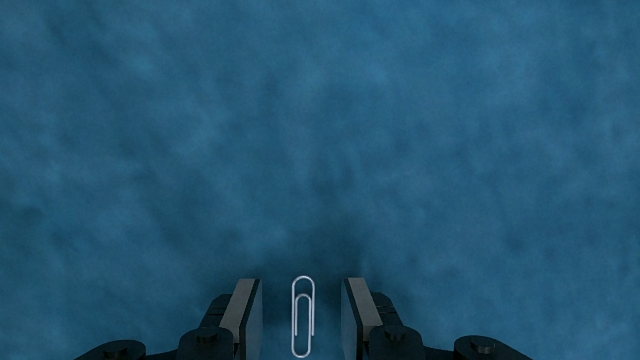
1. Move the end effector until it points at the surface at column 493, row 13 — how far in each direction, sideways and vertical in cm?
5.9 cm right, then 9.2 cm up
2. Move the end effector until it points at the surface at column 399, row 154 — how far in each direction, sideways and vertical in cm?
3.1 cm right, then 4.9 cm up
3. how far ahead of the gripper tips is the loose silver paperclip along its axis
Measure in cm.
0.9 cm
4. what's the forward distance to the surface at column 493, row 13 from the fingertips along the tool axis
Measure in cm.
1.1 cm
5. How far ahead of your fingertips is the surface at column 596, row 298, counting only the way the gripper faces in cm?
1.1 cm
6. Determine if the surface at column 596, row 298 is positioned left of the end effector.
nope
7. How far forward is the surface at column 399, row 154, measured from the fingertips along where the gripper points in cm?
1.0 cm
